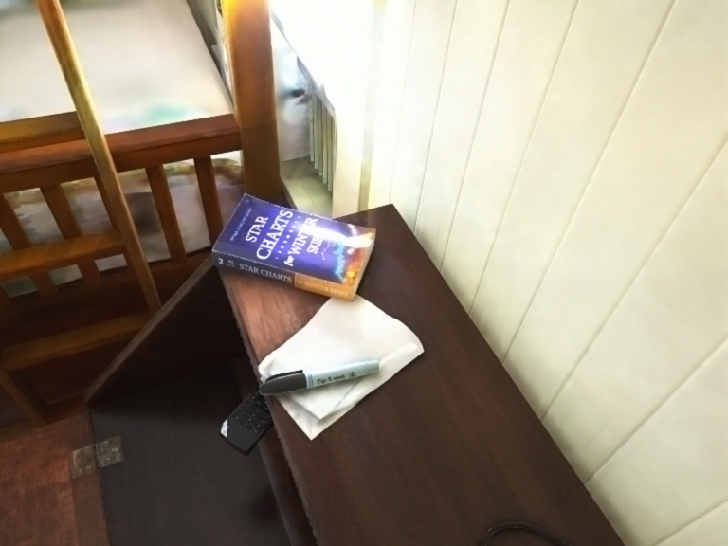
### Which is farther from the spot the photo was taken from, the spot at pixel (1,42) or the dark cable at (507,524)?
The spot at pixel (1,42).

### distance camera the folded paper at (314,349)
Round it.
About 0.67 m.

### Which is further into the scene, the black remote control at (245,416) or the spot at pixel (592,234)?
The black remote control at (245,416).

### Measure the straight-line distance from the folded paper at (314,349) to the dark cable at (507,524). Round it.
About 0.28 m.

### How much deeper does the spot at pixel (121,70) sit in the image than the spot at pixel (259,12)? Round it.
About 0.43 m.

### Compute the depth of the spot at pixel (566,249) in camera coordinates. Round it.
About 0.54 m.

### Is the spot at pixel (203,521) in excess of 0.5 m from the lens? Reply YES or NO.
YES.

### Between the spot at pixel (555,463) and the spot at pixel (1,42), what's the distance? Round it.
About 1.70 m.

